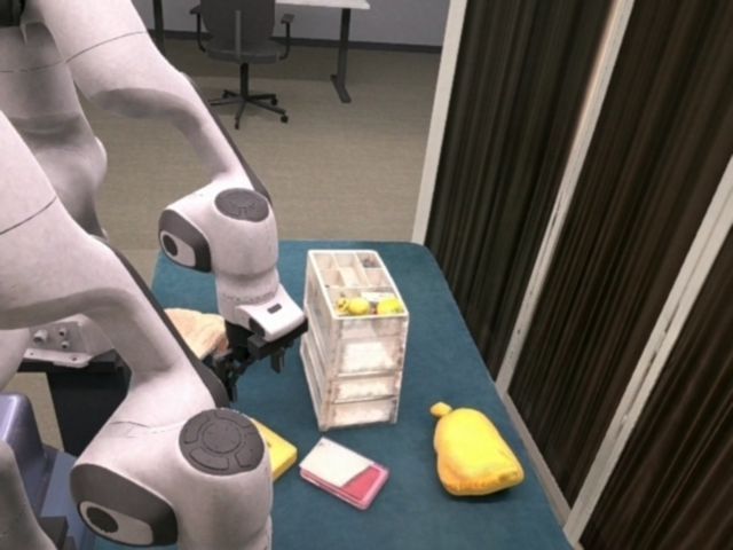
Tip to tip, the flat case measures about 129 mm.
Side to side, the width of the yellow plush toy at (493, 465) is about 113 mm.
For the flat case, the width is 82 mm.
